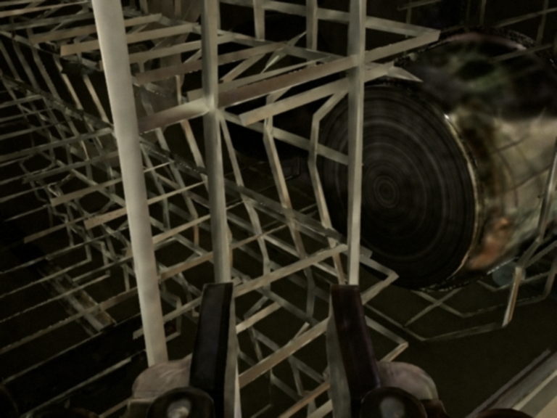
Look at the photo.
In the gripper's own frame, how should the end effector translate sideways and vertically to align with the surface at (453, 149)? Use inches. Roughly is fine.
Go 5in right and 4in down.
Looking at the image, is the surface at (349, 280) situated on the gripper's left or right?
Hmm, right.
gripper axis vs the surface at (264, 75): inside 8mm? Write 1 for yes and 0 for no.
0
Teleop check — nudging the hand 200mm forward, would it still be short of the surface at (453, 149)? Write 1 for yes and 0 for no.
1
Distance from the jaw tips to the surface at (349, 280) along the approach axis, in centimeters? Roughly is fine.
10cm.
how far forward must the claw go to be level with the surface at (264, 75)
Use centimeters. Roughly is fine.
Around 15cm forward.
